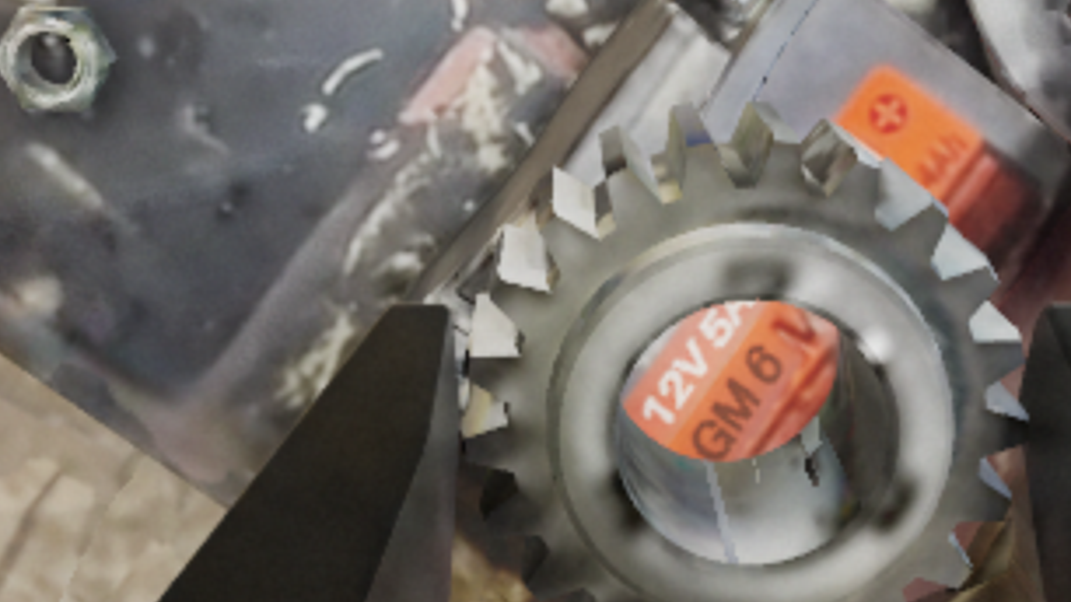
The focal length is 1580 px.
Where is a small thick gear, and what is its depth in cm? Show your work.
Location: (736, 201)
Edges: (535, 596), (934, 198)
Span in pixels = sqrt((934 - 535)^2 + (596 - 198)^2) = 564 px
Physical span: about 3.8 cm
Distance from the camera = focal length * physical span / span in pixels = 1580 * 3.8 / 564 = 10.6 cm
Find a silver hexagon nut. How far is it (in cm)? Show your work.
Location: (96, 50)
Edges: (54, 7), (54, 107)
Span in pixels = 107 - 7 = 100 px
Physical span: about 2.0 cm
Distance from the camera = focal length * physical span / span in pixels = 1580 * 2.0 / 100 = 31.6 cm
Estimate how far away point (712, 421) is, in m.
0.274
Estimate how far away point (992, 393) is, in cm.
10.9
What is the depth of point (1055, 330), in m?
0.100
